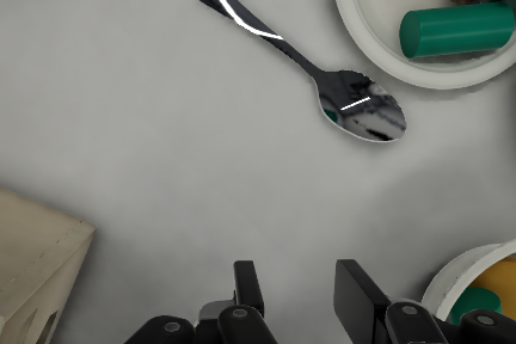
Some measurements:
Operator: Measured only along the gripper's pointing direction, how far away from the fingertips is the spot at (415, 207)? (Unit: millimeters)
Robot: 137 mm.
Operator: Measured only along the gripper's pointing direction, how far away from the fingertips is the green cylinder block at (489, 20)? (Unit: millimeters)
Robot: 118 mm.
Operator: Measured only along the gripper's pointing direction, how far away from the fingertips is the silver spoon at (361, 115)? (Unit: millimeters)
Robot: 135 mm.
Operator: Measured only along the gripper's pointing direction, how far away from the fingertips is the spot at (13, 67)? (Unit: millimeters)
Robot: 139 mm.
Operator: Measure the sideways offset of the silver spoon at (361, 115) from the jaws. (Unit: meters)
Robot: 0.070 m right.
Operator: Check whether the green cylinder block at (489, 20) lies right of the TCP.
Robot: Yes.
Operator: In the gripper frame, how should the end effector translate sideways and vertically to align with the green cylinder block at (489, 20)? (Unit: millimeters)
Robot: 140 mm right, 111 mm up.
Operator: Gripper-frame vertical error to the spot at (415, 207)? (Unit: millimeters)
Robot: 13 mm down.
